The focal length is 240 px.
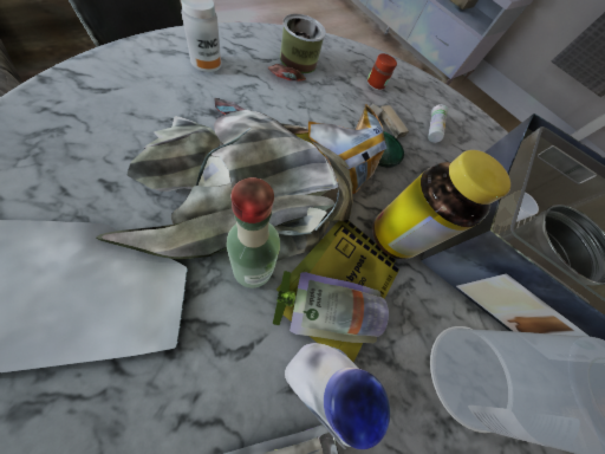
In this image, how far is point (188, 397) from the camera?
23.4cm

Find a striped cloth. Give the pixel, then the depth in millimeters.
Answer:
(173, 157), 303 millimeters

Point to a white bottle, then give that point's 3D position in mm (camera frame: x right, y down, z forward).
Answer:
(319, 357), at (13, 100, 181)

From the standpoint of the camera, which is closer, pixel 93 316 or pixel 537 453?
pixel 93 316

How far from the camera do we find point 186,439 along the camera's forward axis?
0.221 meters

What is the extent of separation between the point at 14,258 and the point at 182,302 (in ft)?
0.555

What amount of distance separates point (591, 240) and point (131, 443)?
54.4cm

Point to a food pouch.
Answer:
(350, 315)

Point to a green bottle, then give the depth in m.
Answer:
(261, 246), 0.195 m

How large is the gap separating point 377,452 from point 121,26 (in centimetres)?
114.1

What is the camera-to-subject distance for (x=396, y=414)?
267 millimetres

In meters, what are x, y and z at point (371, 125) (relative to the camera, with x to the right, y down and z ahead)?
(0.102, -0.149, 0.347)

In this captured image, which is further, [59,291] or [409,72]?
[409,72]

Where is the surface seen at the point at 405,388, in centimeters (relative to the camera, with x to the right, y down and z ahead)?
(12.3, 19.2, 28.1)

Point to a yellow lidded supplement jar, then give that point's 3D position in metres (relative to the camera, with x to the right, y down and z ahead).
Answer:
(403, 222), at (0.125, -0.005, 0.292)

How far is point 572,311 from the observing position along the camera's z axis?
25.9 centimetres

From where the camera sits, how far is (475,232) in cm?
28.1

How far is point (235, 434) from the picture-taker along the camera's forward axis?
9.06 inches

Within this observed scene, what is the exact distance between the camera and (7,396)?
208 mm

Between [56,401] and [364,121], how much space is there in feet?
1.546

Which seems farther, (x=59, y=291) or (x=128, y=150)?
(x=128, y=150)

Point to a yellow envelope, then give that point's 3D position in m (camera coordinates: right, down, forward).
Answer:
(360,263), at (0.083, 0.051, 0.336)

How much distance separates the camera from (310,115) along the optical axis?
448mm
